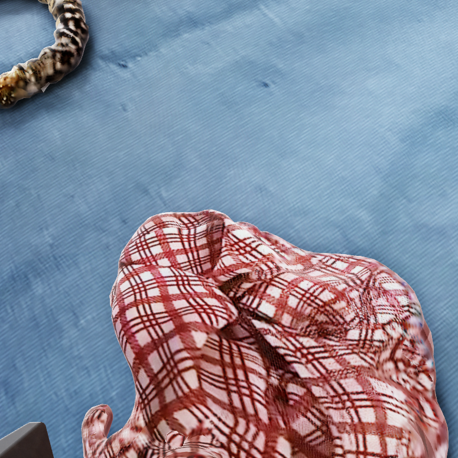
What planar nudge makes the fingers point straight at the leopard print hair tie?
8 centimeters left and 6 centimeters up
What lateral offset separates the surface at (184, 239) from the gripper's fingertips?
3 centimeters left
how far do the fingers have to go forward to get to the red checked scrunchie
2 centimeters
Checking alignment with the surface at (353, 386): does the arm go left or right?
Right
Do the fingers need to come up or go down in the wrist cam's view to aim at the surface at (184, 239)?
Up
